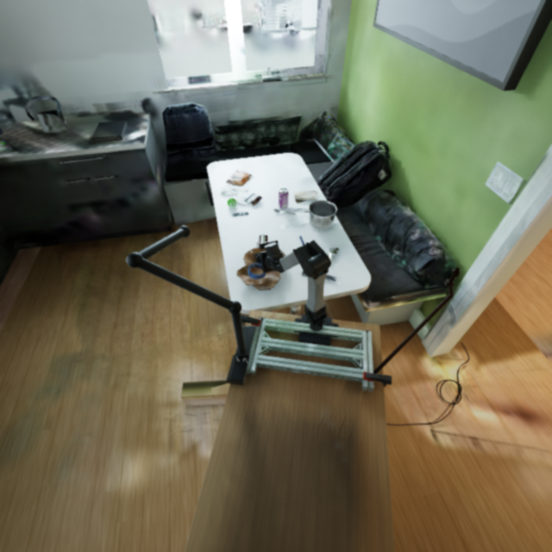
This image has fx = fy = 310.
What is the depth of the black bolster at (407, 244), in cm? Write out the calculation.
Physical size: about 27.5 cm
Endpoints: (393, 258), (426, 226)
Size in the image = sqrt((426 - 393)^2 + (258 - 226)^2) = 46 px
Distance from the camera = focal length * physical size / size in the image = 310 * 27.5 / 46 = 185.3 cm
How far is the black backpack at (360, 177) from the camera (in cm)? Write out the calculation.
Physical size: about 35.4 cm
Endpoints: (343, 155), (372, 192)
Size in the image = sqrt((372 - 343)^2 + (192 - 155)^2) = 47 px
Distance from the camera = focal length * physical size / size in the image = 310 * 35.4 / 47 = 233.5 cm
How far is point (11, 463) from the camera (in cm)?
174.1
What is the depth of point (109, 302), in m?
2.506
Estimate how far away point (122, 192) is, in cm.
266.2
